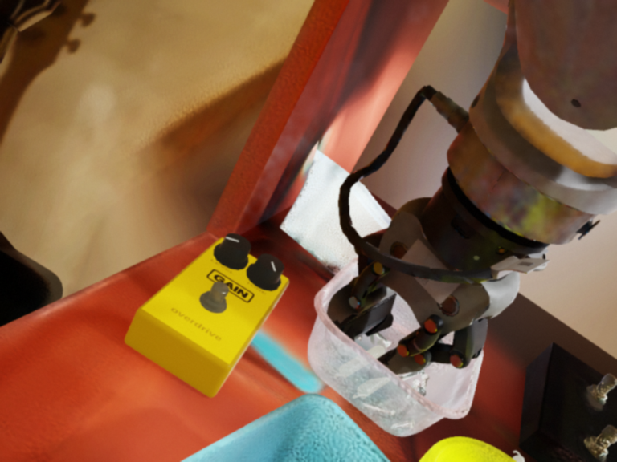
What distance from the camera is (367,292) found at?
0.319m

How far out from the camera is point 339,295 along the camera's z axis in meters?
0.335

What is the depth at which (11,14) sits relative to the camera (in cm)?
68.5

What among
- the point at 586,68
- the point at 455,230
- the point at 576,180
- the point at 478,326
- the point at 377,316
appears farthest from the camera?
the point at 377,316

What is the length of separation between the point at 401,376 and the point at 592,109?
240 mm

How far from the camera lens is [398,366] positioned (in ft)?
1.077

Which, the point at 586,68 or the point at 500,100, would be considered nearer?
the point at 586,68

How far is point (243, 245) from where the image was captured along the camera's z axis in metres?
0.348

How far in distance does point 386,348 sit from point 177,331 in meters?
0.179

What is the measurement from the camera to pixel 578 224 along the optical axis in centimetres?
23.3

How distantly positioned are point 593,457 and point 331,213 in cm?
26.8

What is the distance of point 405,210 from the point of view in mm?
289

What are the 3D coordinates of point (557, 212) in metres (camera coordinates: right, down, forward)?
(0.106, -0.008, 0.225)

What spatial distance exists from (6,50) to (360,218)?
1.819 ft

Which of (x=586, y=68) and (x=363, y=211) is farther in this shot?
(x=363, y=211)

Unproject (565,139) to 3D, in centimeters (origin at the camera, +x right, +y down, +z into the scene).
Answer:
(11.9, -4.2, 24.4)

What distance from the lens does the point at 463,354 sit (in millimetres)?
292
